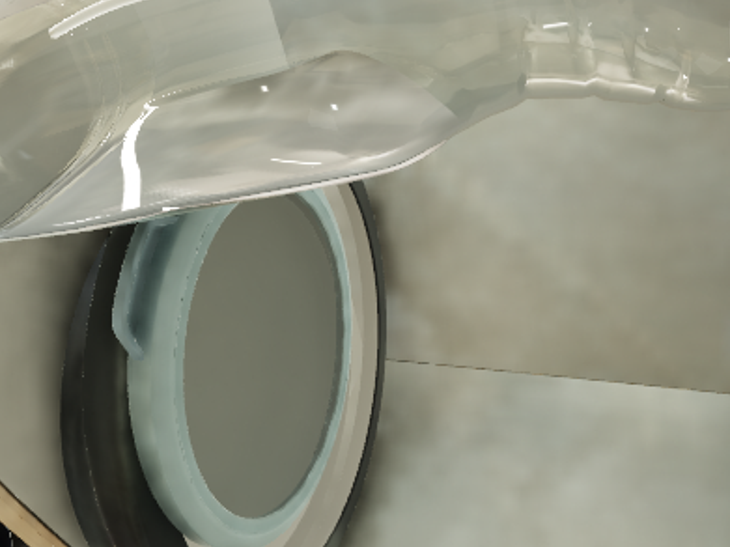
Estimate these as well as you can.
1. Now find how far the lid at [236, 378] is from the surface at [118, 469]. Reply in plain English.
Measured in 3D, the distance from the surface at [118, 469] to the lid at [236, 378] is 6.1 cm.
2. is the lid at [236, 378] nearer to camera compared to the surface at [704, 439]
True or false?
True
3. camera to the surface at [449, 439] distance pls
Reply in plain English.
The surface at [449, 439] is at a depth of 42.1 cm.
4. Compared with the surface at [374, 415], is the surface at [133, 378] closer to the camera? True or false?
True
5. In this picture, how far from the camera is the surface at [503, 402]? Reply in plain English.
From where the picture was taken, the surface at [503, 402] is about 44.2 cm away.
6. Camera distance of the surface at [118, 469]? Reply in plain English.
In this image, the depth of the surface at [118, 469] is roughly 16.2 cm.
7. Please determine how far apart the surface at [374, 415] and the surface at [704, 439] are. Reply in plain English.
The surface at [704, 439] lies at a distance from the surface at [374, 415] of about 27.3 cm.
